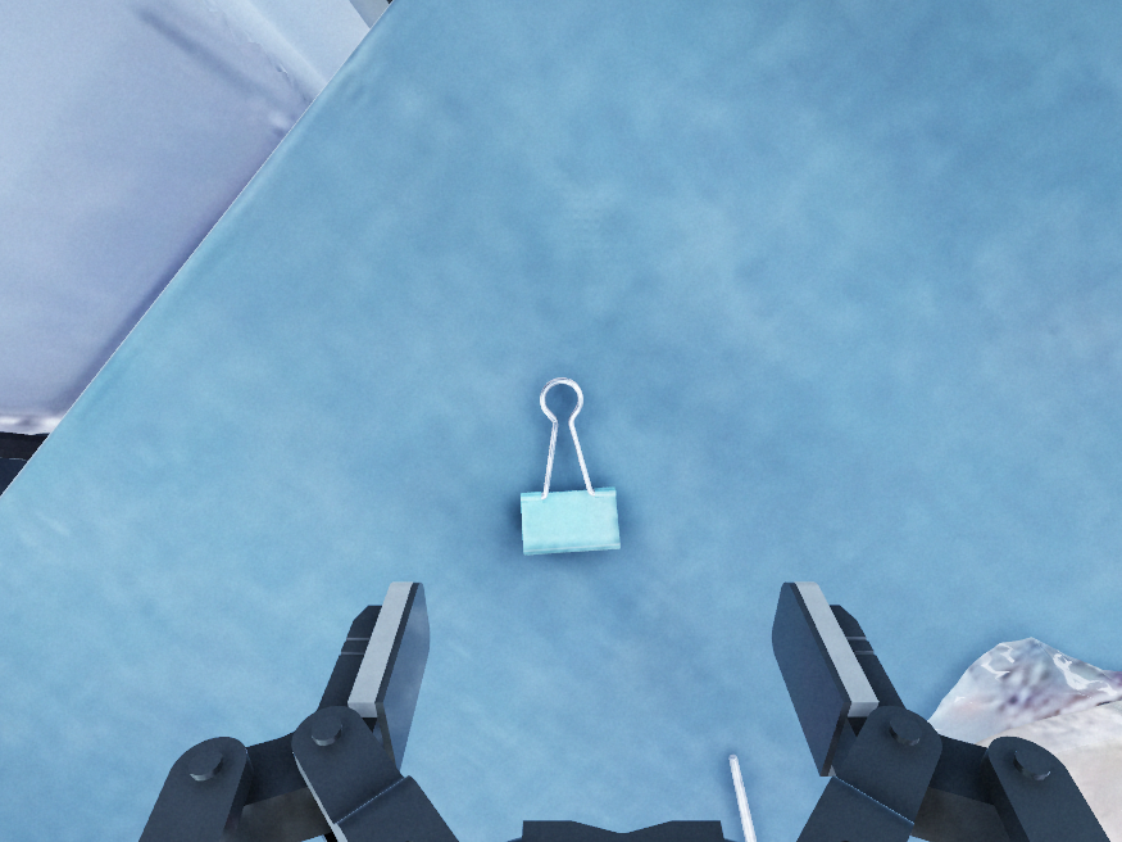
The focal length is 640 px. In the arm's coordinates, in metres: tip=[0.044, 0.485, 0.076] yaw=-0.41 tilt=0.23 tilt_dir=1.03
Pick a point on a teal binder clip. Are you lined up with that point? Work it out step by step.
Teal binder clip: at (577, 514)
Where the gripper would land: (589, 527)
Error right in the image ≈ -0.003 m
Error up in the image ≈ 0.004 m
Image right, in the arm's axes = (cos(yaw), sin(yaw)) = (cos(-0.41), sin(-0.41)) = (0.917, -0.399)
Image up, in the arm's axes = (-sin(yaw), cos(yaw)) = (0.399, 0.917)
Move = error right × image right + error up × image up = -0.003 × (0.917, -0.399) + 0.004 × (0.399, 0.917) = (-0.001, 0.005) m
New position = tip + move = (0.044, 0.485) + (-0.001, 0.005) = (0.043, 0.490) m
Distance to move = √((-0.001)² + 0.005²) = 0.005 m
Lined up (within 0.02 m)? 0.005 < 0.02, so yes
